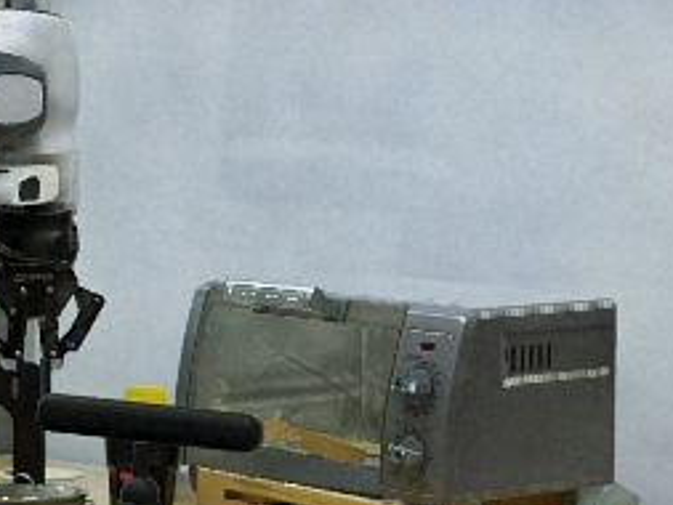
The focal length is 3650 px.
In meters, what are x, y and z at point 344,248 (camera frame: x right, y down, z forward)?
(0.008, -0.004, 3.819)

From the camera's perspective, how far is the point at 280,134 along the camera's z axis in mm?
3873

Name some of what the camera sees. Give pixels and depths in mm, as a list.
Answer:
- grey toaster oven (453, 423): 3270 mm
- pot lid (33, 495): 3356 mm

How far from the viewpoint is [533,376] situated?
3335 mm

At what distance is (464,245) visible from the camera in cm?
372.2

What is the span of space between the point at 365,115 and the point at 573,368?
533 millimetres

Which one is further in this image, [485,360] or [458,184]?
[458,184]

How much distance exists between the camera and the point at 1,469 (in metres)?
3.958

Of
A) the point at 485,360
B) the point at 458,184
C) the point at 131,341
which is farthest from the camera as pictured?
the point at 131,341

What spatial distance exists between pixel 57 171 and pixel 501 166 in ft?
1.828

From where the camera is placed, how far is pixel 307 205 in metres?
3.851

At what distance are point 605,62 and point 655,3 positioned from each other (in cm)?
8.2

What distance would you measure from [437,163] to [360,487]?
0.509 m

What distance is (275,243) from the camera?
387.8 centimetres

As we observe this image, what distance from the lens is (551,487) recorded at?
11.018 ft

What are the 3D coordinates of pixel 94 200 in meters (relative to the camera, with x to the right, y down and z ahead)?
(-0.268, -0.057, 4.041)

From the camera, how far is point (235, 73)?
12.837ft
